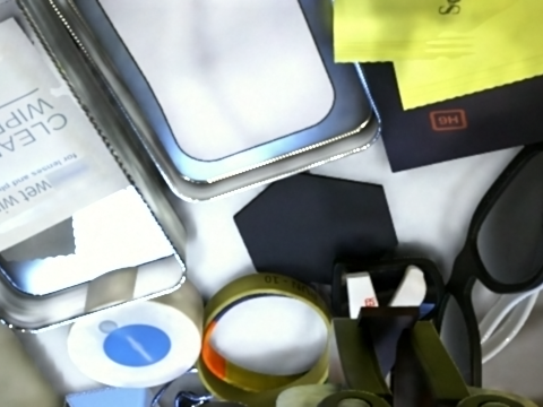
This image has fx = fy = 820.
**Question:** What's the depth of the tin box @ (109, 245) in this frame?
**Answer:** about 33.1 centimetres

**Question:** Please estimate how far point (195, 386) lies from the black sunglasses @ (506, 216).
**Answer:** about 17.4 centimetres

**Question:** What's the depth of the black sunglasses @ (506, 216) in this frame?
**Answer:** about 31.0 centimetres

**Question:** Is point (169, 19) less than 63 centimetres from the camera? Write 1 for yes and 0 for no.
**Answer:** 1

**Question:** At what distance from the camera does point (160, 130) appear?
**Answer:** about 29.5 centimetres

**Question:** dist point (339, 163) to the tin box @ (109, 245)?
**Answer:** about 9.9 centimetres

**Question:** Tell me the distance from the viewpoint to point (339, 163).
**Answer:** about 31.2 centimetres

